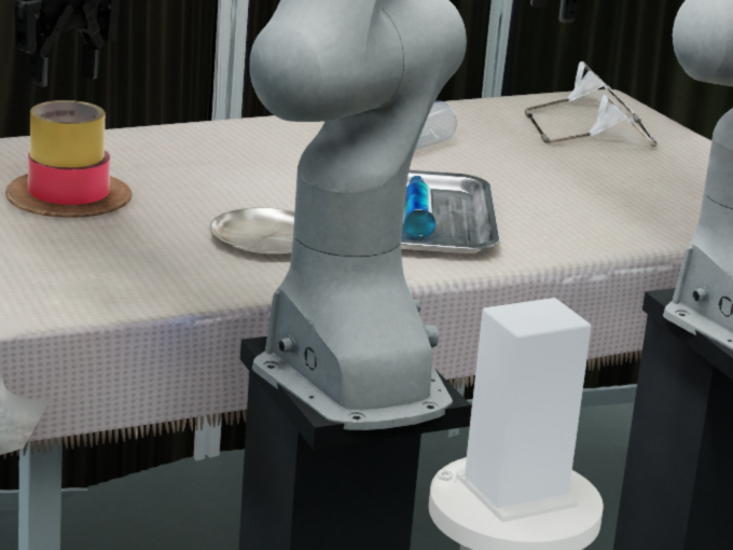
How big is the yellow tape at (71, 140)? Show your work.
True span ≈ 9.1 cm
Opposite edges: (30, 133), (104, 133)
Apparent span = 104 − 30 = 74 px
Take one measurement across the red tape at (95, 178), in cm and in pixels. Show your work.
True span ≈ 10.0 cm
Opposite edges: (28, 179), (109, 176)
Apparent span = √((109 − 28)² + (179 − 176)²) = 81 px
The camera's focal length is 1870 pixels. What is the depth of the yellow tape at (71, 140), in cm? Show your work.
Depth = focal length × true span ÷ apparent span = 1870 × 9.1 ÷ 74 = 230.0 cm
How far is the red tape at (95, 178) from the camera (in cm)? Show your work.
Depth = focal length × true span ÷ apparent span = 1870 × 10.0 ÷ 81 = 230.9 cm
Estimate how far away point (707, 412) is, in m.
2.118
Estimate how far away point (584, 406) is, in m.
3.390
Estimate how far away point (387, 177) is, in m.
1.839
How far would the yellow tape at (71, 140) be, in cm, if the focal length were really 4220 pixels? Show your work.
Depth = focal length × true span ÷ apparent span = 4220 × 9.1 ÷ 74 = 518.9 cm
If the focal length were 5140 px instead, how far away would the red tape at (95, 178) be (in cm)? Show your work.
Depth = focal length × true span ÷ apparent span = 5140 × 10.0 ÷ 81 = 634.6 cm
